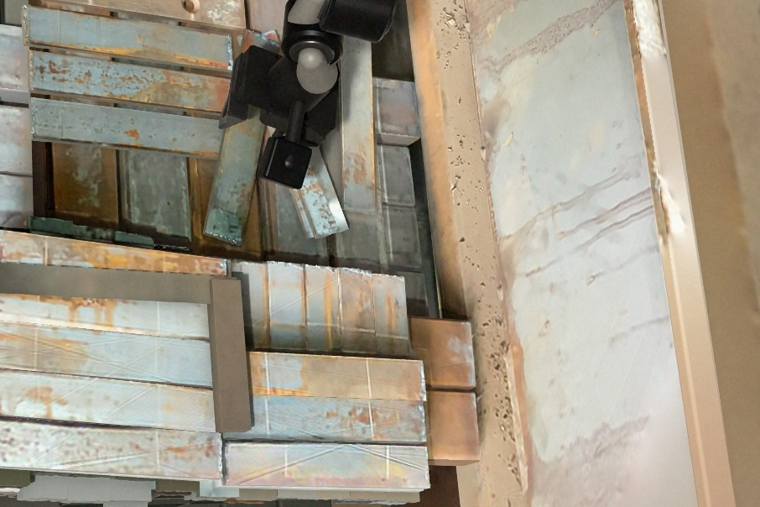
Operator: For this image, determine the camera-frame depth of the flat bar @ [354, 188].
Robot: 1.70 m.
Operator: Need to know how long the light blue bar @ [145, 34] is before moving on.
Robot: 0.23 m.
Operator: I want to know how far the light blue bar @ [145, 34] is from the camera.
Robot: 1.61 m.
